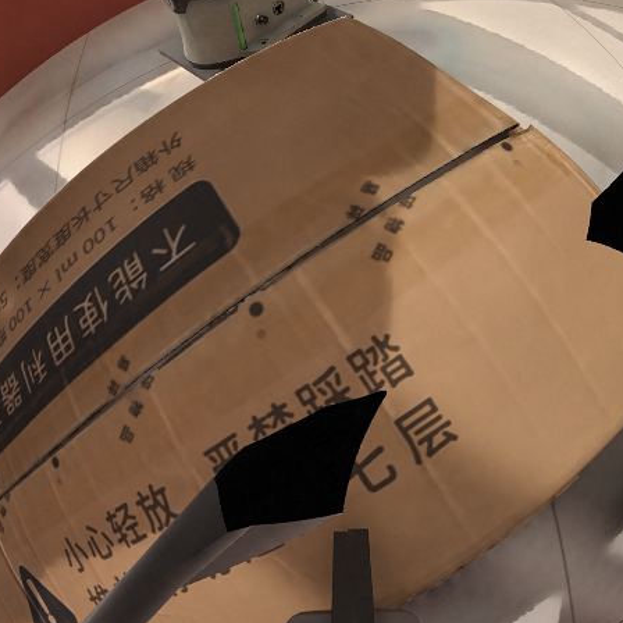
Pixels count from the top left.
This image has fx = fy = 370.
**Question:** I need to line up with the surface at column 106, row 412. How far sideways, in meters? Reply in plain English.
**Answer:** Taken left-right from the claw, the surface at column 106, row 412 is located 0.112 m to the left.

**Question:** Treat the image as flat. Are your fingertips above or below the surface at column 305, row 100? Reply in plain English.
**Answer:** The fingertips appear below the surface at column 305, row 100 in the image.

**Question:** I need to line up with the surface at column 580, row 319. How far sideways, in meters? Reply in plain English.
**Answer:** Taken left-right from the claw, the surface at column 580, row 319 is located 0.097 m to the right.

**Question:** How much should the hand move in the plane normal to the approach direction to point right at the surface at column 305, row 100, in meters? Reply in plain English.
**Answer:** The alignment correction needed for the surface at column 305, row 100 in the gripper's own frame is 0.021 m to the left and 0.160 m up.

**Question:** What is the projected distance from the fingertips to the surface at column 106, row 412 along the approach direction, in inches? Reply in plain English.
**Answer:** The approach depth from the fingertips to the surface at column 106, row 412 is about 1.9 in.

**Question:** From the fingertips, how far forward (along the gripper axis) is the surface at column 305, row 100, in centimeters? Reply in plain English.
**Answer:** Counting only the direction the gripper points, the surface at column 305, row 100 is ahead of the jaw tips by 12.2 cm.

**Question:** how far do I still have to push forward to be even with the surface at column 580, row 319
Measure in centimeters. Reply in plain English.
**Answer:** Looking down the gripper's axis, the fingertips are behind the surface at column 580, row 319 by 4.9 cm.

